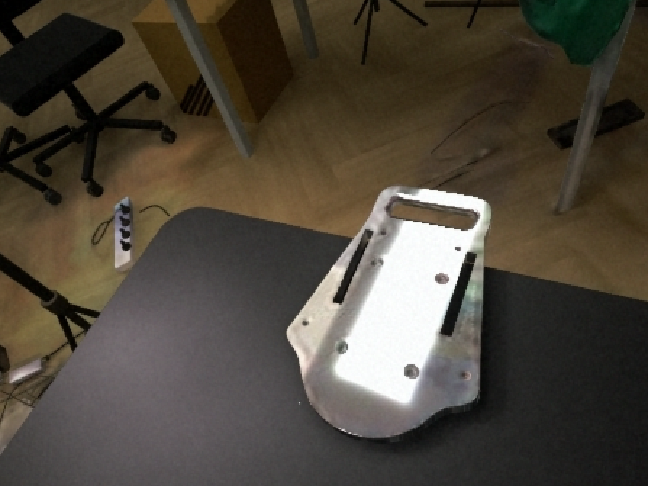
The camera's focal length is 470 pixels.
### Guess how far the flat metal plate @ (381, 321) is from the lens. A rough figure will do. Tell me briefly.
18 in, roughly.

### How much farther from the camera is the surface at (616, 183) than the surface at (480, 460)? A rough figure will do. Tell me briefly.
About 40 in.

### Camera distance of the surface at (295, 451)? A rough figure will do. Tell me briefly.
Depth: 17 in.

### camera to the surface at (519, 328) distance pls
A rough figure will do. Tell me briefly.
It's about 18 in away.

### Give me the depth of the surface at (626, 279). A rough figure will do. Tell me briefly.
I'd say 48 in.

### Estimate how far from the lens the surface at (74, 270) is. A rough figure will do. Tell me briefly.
Depth: 67 in.

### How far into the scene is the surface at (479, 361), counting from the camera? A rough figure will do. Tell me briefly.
About 16 in from the camera.

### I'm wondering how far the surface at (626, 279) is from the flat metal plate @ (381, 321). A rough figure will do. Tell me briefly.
Somewhere around 41 in.

